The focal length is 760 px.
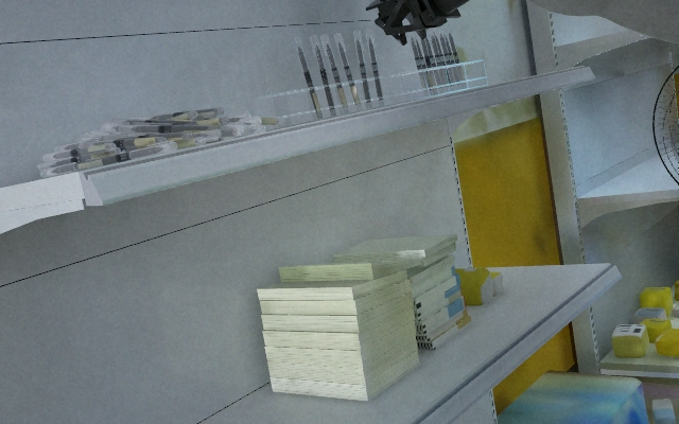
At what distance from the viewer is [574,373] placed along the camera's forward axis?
2.227 meters

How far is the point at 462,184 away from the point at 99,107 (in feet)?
3.834

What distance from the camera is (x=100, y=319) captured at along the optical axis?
3.521 ft

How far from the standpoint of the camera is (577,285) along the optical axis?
5.022 feet

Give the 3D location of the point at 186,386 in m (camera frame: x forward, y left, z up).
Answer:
(1.184, 0.238, -0.271)

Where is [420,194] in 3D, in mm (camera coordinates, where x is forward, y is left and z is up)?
(1714, -182, 39)

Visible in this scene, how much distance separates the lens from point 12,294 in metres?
0.977

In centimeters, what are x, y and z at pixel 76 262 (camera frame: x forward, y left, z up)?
(104.9, 36.1, -6.9)

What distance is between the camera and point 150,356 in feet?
3.724

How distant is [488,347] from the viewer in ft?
4.204

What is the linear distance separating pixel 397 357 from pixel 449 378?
90 millimetres

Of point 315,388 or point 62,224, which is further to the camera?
point 315,388

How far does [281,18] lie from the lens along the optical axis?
1.389m

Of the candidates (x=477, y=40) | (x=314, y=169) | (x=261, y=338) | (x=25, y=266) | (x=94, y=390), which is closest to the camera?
(x=25, y=266)

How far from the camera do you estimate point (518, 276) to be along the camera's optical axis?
1701 mm

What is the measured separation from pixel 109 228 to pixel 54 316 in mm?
146

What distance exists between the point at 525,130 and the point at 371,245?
1086 mm

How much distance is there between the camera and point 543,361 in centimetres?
237.5

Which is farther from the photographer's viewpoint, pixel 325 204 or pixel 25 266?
pixel 325 204

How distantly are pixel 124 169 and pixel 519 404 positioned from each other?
1651 mm

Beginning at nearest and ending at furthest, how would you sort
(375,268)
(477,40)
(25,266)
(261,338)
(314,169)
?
(25,266), (375,268), (261,338), (314,169), (477,40)

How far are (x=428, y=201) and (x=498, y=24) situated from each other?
30.54 inches

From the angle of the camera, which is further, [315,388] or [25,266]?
[315,388]
